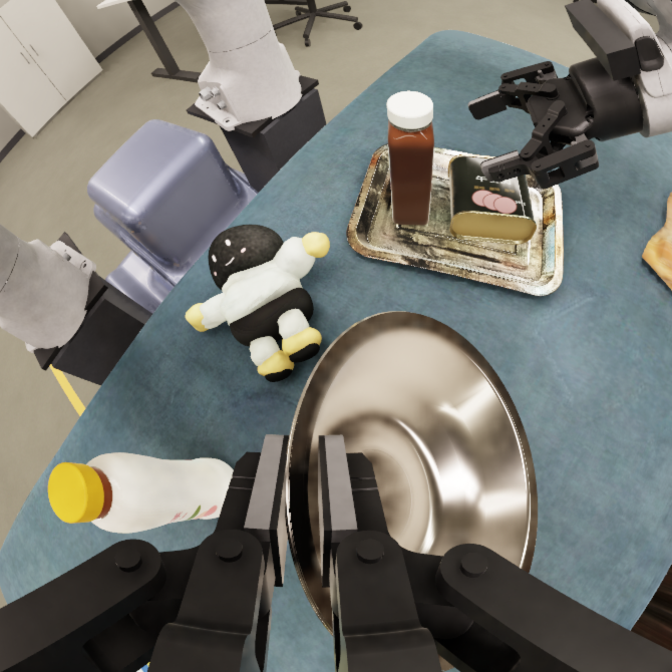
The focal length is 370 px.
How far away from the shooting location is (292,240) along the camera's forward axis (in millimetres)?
362

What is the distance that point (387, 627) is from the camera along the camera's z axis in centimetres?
4.5

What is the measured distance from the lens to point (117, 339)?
540 millimetres

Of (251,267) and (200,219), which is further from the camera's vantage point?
(200,219)

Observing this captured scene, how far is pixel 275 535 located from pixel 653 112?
0.361 m

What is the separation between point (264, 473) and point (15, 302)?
493 mm

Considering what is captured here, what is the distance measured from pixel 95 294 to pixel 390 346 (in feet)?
1.633

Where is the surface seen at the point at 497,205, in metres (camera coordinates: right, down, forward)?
(0.177, -0.138, 0.360)

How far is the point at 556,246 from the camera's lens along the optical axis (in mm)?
374

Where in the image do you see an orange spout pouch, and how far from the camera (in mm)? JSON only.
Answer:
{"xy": [669, 248], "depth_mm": 341}

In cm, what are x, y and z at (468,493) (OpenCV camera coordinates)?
(6.7, 8.0, 16.9)

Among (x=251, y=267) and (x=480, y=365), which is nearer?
(x=480, y=365)

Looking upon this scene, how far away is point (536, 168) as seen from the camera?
24.8 centimetres

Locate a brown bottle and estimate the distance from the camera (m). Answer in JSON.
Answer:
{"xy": [418, 149], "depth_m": 0.307}

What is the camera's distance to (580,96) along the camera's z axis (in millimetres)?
227

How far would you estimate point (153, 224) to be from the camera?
0.529 metres

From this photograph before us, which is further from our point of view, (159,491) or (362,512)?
(159,491)

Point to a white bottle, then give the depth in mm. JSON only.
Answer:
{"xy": [140, 489], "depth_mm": 205}

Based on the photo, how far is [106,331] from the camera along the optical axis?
51.1 centimetres

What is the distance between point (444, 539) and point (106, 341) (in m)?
0.563
